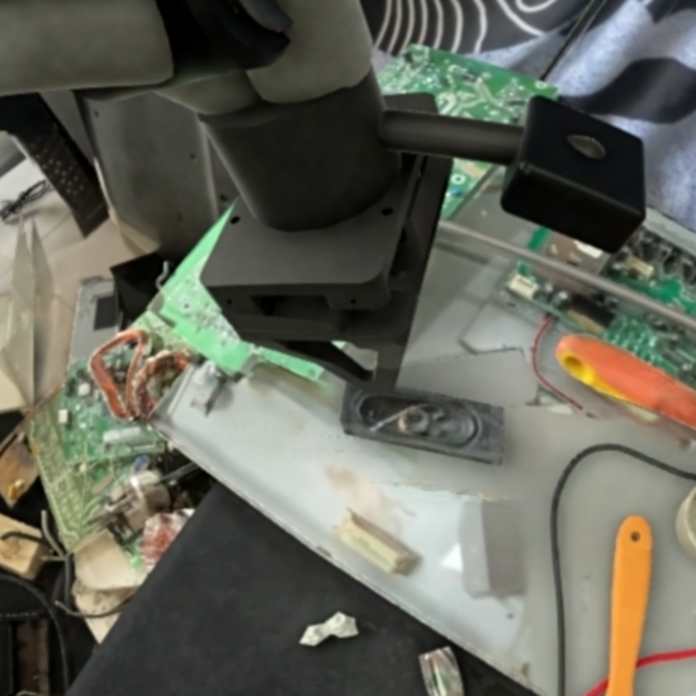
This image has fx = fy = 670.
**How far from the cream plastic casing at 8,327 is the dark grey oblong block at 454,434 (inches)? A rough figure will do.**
34 inches

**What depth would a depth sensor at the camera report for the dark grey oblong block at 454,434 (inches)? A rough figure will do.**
13 inches

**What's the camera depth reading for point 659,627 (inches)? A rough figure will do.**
12 inches

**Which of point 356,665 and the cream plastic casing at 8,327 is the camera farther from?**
The cream plastic casing at 8,327

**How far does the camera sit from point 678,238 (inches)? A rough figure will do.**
15 inches

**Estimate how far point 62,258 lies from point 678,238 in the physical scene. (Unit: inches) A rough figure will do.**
39 inches

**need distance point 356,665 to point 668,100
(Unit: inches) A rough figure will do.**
16 inches

